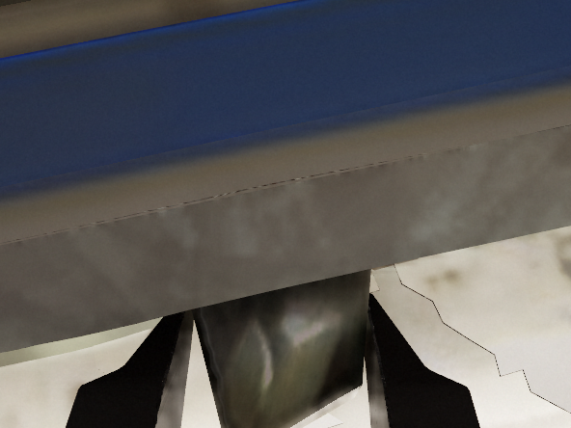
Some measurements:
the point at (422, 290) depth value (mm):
183
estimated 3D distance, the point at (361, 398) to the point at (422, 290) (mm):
29
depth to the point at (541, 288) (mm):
182
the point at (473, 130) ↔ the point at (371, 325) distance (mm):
52
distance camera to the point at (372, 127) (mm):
88
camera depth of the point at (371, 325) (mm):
132
